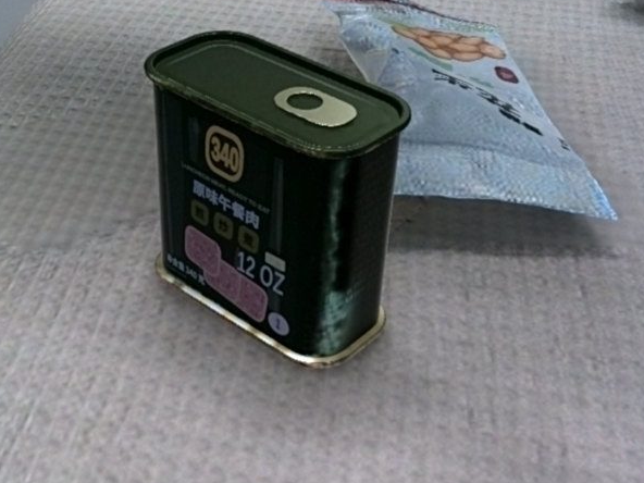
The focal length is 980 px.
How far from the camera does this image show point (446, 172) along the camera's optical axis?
0.409 m

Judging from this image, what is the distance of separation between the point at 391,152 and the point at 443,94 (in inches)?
4.57

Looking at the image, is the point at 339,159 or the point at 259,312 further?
the point at 259,312

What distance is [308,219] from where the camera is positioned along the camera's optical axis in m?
0.318

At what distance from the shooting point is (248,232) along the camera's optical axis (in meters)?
0.340

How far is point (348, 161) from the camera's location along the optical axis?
12.02 inches

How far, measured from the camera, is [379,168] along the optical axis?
0.319 m

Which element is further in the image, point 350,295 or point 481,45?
point 481,45

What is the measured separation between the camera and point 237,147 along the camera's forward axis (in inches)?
12.76

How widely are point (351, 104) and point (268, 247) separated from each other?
5.6 cm

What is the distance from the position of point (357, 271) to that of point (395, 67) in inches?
5.38

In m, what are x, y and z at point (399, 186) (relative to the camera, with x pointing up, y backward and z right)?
(0.023, -0.406, 0.032)

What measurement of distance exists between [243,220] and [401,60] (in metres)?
0.142

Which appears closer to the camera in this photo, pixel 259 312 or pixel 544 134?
pixel 259 312

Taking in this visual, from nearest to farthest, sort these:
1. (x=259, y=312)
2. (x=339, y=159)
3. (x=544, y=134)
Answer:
(x=339, y=159) < (x=259, y=312) < (x=544, y=134)

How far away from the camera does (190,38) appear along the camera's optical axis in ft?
1.176

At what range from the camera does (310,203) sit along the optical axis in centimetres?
31.4

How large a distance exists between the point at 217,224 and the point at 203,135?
0.035m

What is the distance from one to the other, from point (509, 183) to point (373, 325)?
3.64 inches

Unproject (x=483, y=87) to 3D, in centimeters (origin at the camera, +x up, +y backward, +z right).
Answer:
(7.2, -46.2, 7.5)

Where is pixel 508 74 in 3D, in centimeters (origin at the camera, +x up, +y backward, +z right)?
(8.4, -50.3, 9.4)

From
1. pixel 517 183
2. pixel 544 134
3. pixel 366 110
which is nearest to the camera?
pixel 366 110

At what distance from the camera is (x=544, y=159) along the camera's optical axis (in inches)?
16.92
